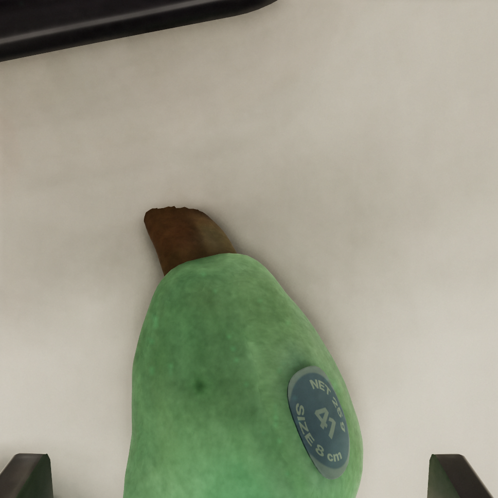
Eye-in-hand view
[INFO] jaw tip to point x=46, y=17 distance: 11.4 centimetres
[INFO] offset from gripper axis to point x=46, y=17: left by 4.5 centimetres, up by 10.3 centimetres
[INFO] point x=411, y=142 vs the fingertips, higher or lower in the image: higher
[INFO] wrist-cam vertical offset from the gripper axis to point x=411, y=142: up by 7.5 centimetres
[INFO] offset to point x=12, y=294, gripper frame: left by 7.2 centimetres, up by 2.8 centimetres, forward by 4.5 centimetres
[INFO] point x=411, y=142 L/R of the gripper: right
